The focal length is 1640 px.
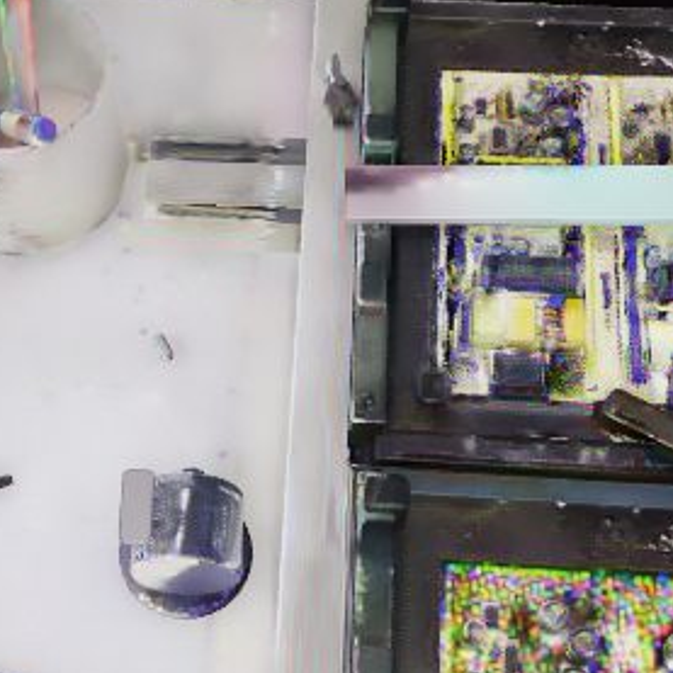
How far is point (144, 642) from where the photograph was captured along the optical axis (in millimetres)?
640

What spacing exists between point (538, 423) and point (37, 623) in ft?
0.69

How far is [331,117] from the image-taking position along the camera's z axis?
682 millimetres

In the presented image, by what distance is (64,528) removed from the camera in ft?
2.17

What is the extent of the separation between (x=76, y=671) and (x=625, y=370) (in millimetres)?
240

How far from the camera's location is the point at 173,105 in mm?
761

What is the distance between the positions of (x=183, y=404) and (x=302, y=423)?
3.53 inches

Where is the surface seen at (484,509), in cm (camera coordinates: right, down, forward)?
(5.3, 6.2, 59.8)

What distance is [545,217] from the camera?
0.63 metres

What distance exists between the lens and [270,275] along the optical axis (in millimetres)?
721

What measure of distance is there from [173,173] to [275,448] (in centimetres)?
13.0

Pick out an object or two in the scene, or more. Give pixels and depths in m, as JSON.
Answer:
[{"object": "pale cyan bar", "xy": [625, 198], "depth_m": 0.638}]

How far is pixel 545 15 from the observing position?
2.304 ft

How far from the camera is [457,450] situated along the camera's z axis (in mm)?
601

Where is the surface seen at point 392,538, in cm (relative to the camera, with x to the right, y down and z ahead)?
(1.9, 7.0, 57.3)
